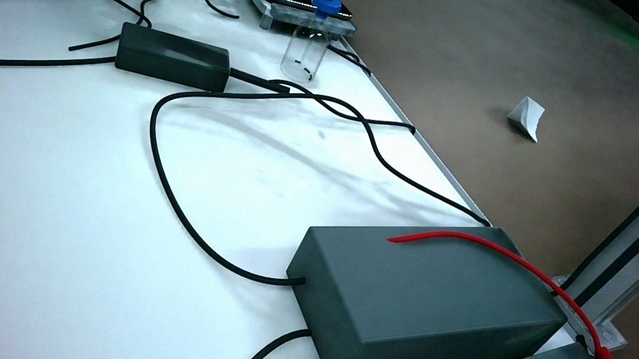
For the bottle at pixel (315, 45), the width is 4.2 cm.
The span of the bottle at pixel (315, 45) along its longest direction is 8.1 cm.
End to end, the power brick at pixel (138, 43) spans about 10.9 cm.
